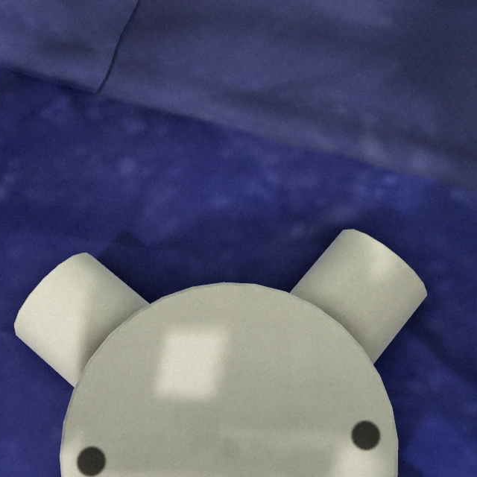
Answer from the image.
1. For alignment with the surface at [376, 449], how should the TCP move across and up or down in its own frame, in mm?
29 mm to the right / 18 mm down.
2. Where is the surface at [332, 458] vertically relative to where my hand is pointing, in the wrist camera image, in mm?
19 mm down.
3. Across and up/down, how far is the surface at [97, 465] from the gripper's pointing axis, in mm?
25 mm to the left / 21 mm down.
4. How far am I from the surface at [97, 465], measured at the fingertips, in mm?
37 mm.
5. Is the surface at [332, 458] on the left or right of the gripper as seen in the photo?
Right.
